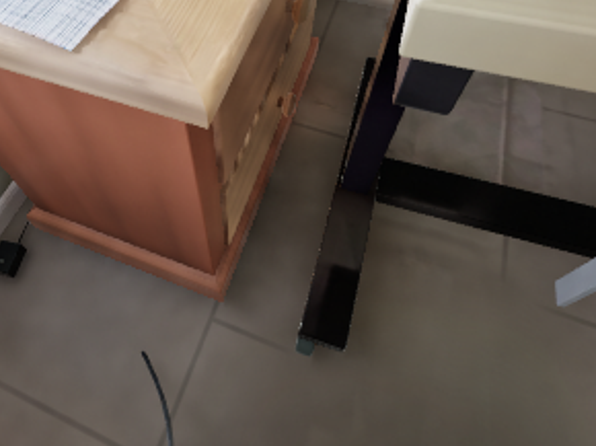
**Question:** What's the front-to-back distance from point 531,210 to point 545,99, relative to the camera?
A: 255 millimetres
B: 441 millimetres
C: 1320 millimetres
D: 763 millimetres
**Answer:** A

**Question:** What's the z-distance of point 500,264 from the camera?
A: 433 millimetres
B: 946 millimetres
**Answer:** B

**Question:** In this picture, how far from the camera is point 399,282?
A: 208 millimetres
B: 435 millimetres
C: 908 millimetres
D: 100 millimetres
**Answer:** C

